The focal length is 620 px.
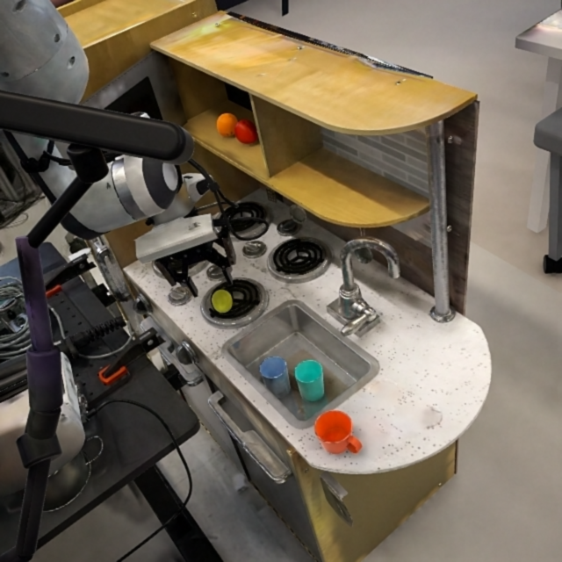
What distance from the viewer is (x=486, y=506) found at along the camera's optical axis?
4.623ft

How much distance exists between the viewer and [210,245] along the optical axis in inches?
42.57

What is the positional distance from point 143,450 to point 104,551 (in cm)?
81.1

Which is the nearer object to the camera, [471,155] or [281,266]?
[471,155]

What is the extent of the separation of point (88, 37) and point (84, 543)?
116.3 cm

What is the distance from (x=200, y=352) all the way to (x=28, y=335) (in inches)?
12.13

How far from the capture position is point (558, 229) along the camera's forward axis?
5.795 ft

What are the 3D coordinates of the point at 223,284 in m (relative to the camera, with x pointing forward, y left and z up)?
(1.240, 0.115, -0.006)

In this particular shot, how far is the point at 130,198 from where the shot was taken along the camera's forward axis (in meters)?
0.88

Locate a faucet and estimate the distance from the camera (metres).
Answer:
[352, 244], 1.003 metres

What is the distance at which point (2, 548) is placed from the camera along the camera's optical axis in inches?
30.41

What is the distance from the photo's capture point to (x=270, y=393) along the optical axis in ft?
3.42

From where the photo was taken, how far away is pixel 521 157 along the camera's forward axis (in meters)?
2.34

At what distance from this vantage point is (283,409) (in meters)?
1.02

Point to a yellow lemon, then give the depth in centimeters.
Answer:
[220, 299], 116.0 centimeters

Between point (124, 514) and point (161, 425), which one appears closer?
point (161, 425)

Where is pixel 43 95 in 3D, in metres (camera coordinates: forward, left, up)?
(0.708, 0.272, 0.213)

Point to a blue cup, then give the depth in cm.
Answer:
(277, 382), 108.1 cm

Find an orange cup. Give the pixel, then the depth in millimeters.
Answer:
(335, 428), 969 millimeters

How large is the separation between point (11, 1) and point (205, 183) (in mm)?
459

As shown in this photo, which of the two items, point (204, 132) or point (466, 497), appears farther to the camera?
point (466, 497)

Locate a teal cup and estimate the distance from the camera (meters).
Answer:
[309, 377], 1.113 meters

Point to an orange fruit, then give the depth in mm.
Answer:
(227, 122), 1178 mm
